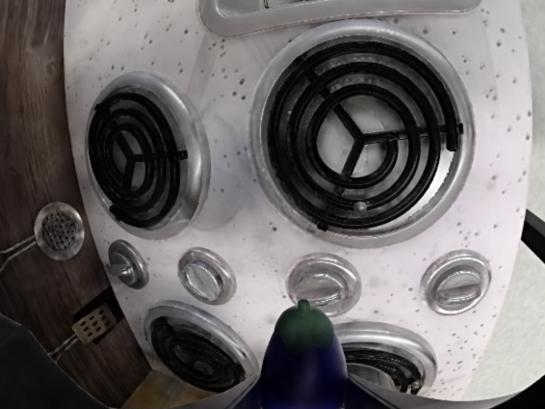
distance from the purple eggplant seen at (303, 334) to the dial seen at (463, 279) - 5 inches
distance camera to the purple eggplant seen at (303, 334) - 3 inches
est. distance the spot at pixel (147, 145) to the silver round skimmer seen at (46, 249) - 6 inches
farthest of the silver round skimmer seen at (46, 249) and the dial seen at (463, 279) - the silver round skimmer
the spot at pixel (456, 302) depth value - 6 inches
the spot at pixel (203, 49) camera range - 6 inches
